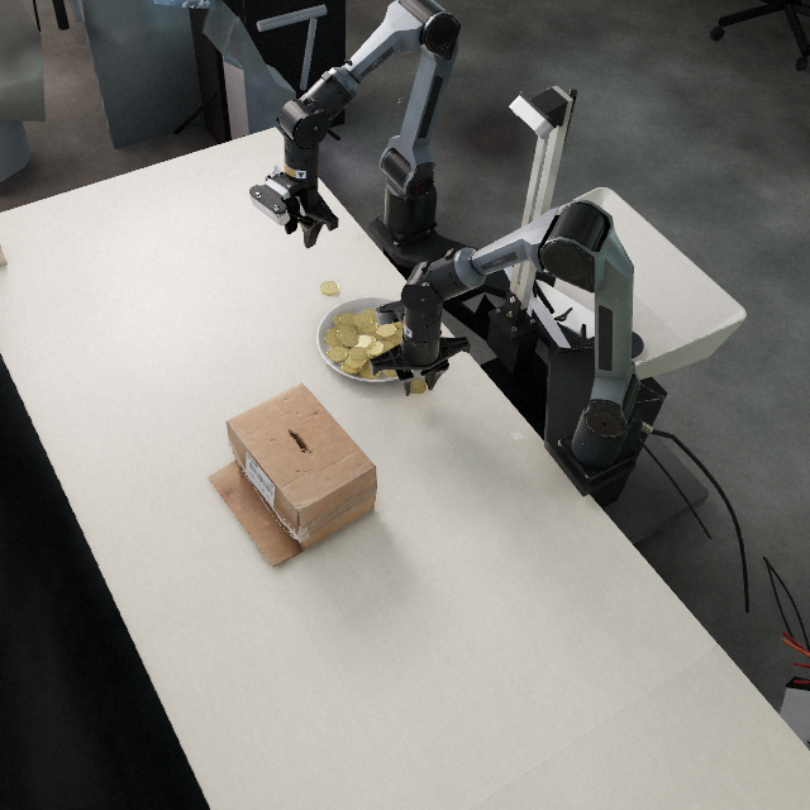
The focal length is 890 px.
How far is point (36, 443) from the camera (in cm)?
229.9
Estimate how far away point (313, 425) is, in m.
1.325
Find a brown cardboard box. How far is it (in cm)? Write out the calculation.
Pixel: (325, 480)
Edge pixels: (245, 410), (335, 531)
Size in pixels = √((335 - 245)² + (531 - 410)²) = 151 px
Real size ≈ 22.5 cm
Distance from the camera = focal length × real size / size in pixels = 890 × 22.5 / 151 = 132.6 cm
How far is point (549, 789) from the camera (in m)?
1.126
